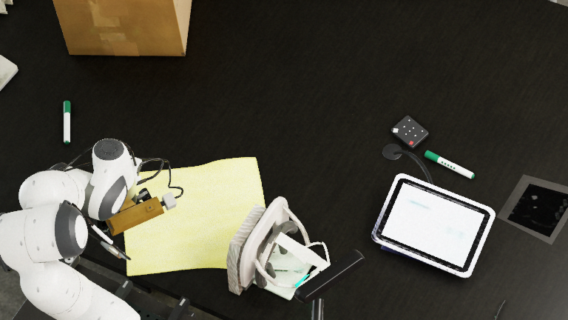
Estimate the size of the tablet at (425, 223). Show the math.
Real size ≈ 27.4 cm
Endpoints: (383, 207), (482, 246)
Size in pixels = sqrt((482 - 383)^2 + (246 - 207)^2) = 106 px
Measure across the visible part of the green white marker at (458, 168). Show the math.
Real size ≈ 10.5 cm
Endpoints: (438, 159), (473, 176)
Size in pixels = sqrt((473 - 438)^2 + (176 - 159)^2) = 39 px
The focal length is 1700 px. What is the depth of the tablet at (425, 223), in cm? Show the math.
Depth = focal length * real size / size in pixels = 1700 * 27.4 / 106 = 439.4 cm
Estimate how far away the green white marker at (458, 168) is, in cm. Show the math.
Depth = focal length * real size / size in pixels = 1700 * 10.5 / 39 = 457.7 cm
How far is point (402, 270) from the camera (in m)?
4.304
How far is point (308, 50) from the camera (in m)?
4.694
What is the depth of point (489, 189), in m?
4.411
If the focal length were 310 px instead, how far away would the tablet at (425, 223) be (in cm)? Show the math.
Depth = focal length * real size / size in pixels = 310 * 27.4 / 106 = 80.1 cm
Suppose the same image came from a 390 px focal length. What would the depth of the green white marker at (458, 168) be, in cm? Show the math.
Depth = focal length * real size / size in pixels = 390 * 10.5 / 39 = 105.0 cm
